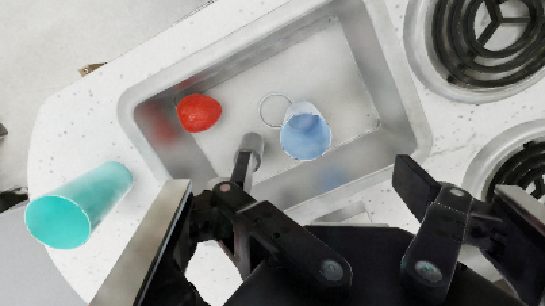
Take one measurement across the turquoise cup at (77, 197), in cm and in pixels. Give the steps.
Actual span: about 4.6 cm
Endpoints: (68, 180), (95, 231)
Span in the image = sqrt((95 - 68)^2 + (231 - 180)^2) = 58 px
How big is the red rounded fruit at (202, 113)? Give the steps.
Actual span: about 4.5 cm
Endpoints: (177, 113), (221, 113)
Span in the image = 221 - 177 = 44 px
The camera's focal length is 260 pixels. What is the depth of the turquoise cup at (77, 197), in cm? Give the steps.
Distance from the camera = focal length * actual span / span in the image = 260 * 4.6 / 58 = 20.6 cm
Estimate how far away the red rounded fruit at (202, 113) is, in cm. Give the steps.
Distance from the camera = focal length * actual span / span in the image = 260 * 4.5 / 44 = 26.6 cm
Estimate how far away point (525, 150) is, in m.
0.23
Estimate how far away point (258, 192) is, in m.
0.31
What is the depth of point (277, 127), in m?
0.31
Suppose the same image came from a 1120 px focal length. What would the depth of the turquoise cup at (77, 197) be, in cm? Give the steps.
Distance from the camera = focal length * actual span / span in the image = 1120 * 4.6 / 58 = 88.8 cm
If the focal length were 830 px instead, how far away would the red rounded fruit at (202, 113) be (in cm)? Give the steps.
Distance from the camera = focal length * actual span / span in the image = 830 * 4.5 / 44 = 84.9 cm
